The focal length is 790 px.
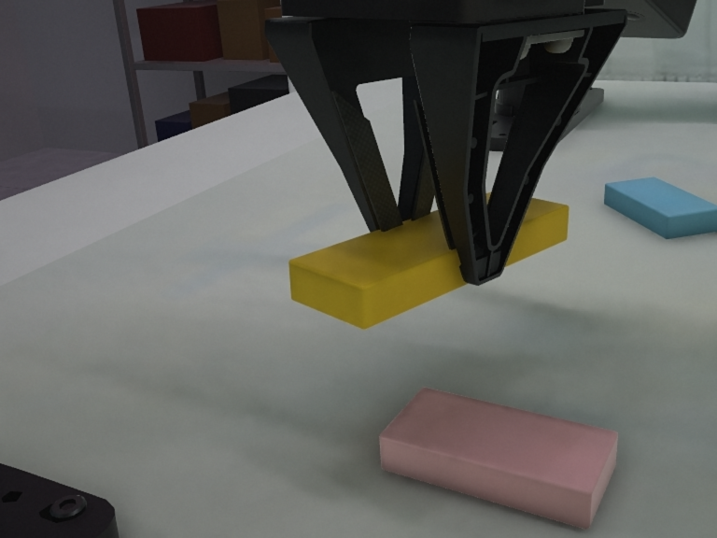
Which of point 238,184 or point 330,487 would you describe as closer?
point 330,487

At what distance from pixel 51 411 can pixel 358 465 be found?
0.384ft

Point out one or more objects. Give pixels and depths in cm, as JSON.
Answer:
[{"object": "light blue block", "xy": [656, 207], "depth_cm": 40.4}, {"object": "pink block", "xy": [485, 464], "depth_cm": 21.9}]

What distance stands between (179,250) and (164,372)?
0.438ft

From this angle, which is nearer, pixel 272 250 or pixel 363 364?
pixel 363 364

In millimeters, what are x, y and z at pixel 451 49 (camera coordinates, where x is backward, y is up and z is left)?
(-181, 50, -21)

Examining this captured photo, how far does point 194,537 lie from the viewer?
21.8 cm

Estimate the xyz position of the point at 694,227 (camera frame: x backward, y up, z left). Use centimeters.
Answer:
(-39.7, 2.1, -16.8)

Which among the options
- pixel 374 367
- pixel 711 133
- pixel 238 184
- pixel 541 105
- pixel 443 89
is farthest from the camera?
pixel 711 133

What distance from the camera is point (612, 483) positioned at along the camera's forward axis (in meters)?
0.228

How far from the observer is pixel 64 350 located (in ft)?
1.071

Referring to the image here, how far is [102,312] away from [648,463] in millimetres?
240

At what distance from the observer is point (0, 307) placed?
371 millimetres

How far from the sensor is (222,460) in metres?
0.249

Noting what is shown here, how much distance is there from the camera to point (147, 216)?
0.486 meters

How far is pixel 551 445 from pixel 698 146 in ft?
1.311

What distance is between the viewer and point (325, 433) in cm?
26.0

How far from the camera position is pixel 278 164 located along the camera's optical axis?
0.579 m
